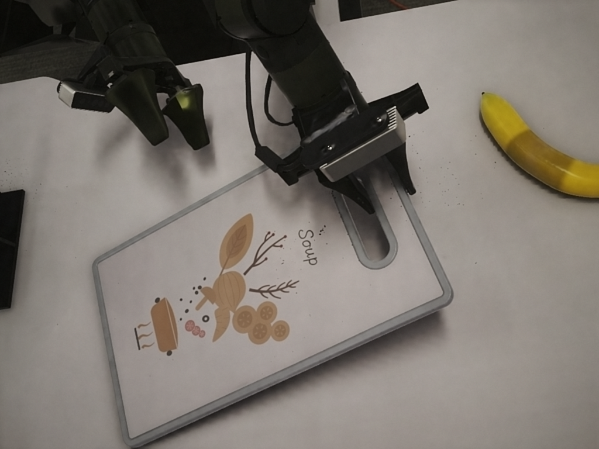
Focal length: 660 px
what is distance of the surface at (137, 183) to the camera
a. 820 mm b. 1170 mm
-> a
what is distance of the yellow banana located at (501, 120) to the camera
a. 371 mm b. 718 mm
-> b
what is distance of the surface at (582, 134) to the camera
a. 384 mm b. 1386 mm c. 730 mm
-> c
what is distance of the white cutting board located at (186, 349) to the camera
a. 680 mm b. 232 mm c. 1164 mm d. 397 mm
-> a
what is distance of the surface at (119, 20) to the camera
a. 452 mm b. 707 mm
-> b
